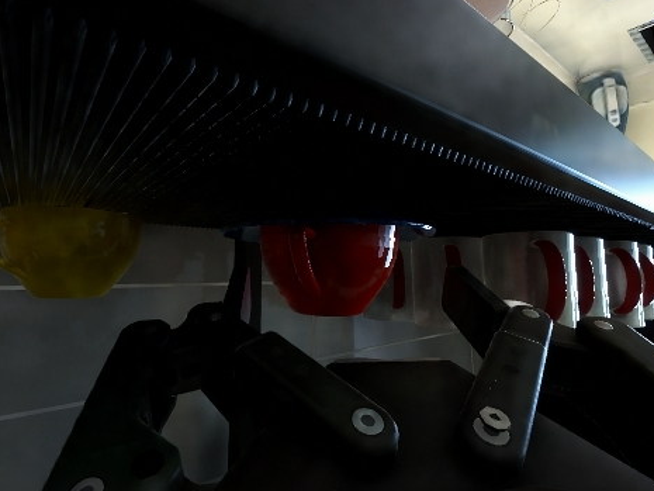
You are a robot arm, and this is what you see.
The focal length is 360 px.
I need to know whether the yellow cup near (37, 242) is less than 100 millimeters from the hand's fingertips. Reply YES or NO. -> NO
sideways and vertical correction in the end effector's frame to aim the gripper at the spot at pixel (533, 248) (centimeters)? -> Right by 22.0 centimeters; down by 5.8 centimeters
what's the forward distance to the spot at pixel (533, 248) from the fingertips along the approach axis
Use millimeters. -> 168 millimeters
